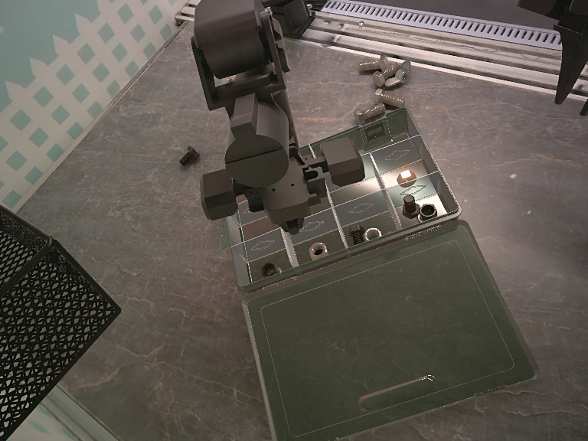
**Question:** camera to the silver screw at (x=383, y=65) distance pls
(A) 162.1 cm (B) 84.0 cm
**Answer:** B

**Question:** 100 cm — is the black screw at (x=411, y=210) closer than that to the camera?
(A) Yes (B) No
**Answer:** A

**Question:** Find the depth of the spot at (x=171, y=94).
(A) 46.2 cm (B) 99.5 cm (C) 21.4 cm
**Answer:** B

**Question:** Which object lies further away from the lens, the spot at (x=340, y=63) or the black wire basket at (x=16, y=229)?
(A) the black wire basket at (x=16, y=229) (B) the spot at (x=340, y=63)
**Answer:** B

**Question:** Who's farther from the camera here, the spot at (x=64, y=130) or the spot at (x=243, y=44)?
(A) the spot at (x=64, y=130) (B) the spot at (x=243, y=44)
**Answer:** A

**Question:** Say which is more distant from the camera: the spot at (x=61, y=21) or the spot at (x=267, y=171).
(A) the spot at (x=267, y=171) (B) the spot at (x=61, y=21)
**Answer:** B

